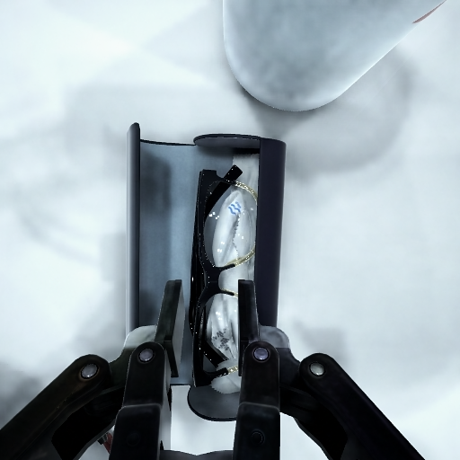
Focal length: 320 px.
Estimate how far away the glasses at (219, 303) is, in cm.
19.8
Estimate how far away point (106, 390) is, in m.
0.105
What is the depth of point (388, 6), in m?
0.091
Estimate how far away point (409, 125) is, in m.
0.206
